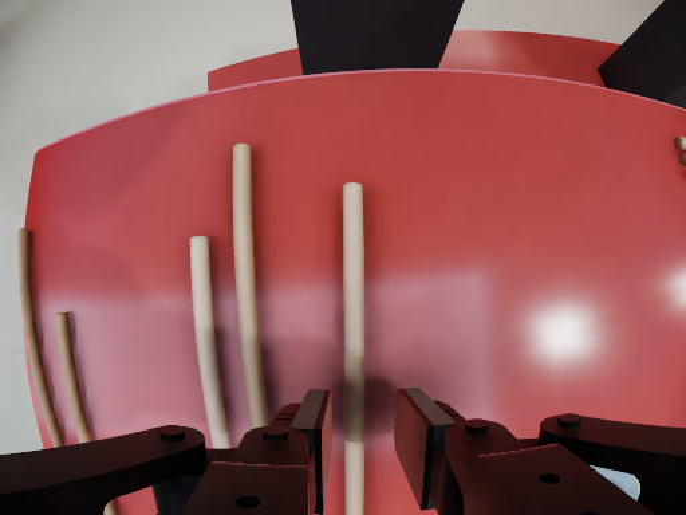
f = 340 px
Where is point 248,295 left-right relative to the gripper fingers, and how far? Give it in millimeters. left by 37
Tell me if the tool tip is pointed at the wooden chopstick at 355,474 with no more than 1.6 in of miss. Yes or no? yes
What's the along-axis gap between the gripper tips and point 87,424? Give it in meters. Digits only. 0.013
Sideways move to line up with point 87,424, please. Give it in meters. left by 0.114
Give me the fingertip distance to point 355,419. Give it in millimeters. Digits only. 9
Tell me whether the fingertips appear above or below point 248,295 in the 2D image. below
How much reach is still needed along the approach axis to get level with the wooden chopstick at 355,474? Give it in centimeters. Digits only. 0.9
